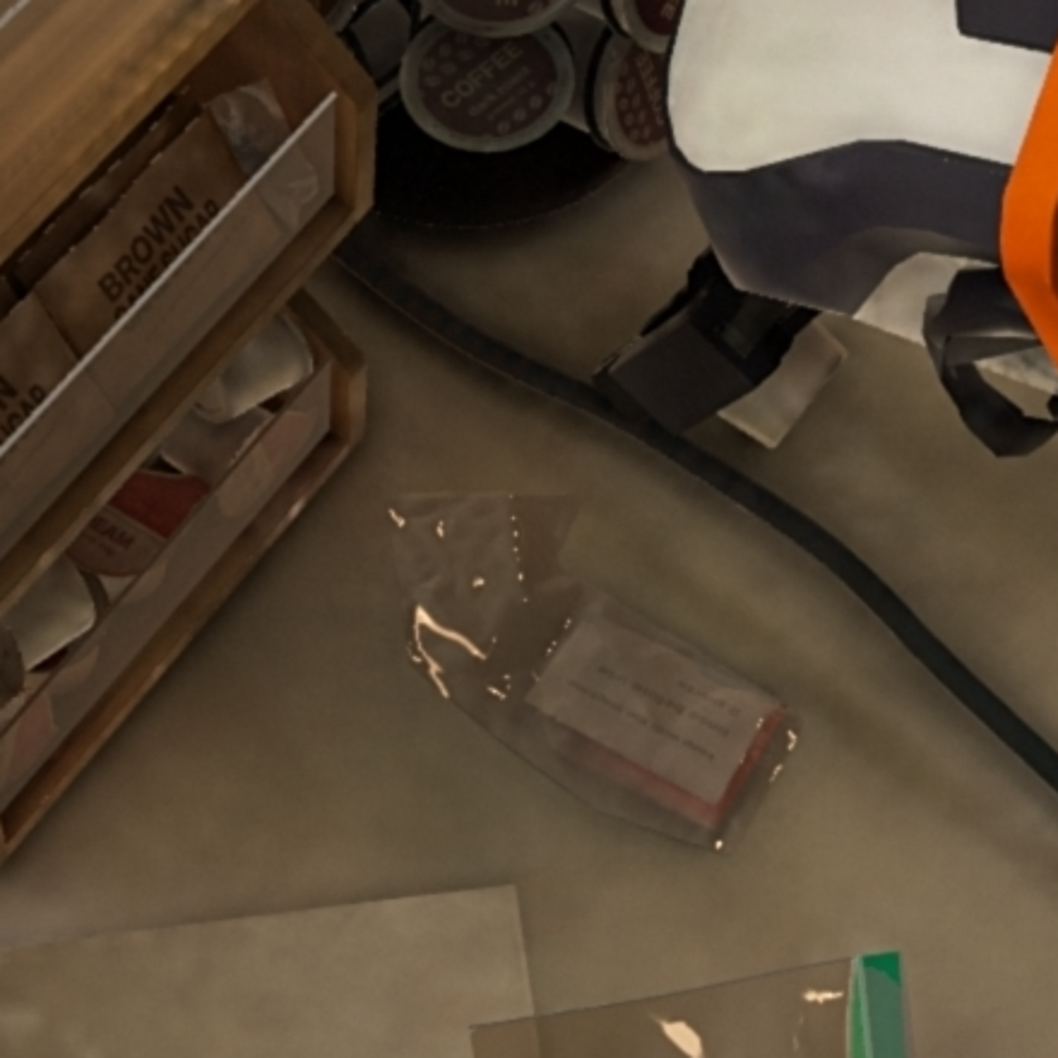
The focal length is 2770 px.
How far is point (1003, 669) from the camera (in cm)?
83.4
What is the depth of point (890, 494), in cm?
85.6
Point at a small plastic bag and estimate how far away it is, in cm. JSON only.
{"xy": [539, 655], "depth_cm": 79.4}
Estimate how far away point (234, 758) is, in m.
0.778
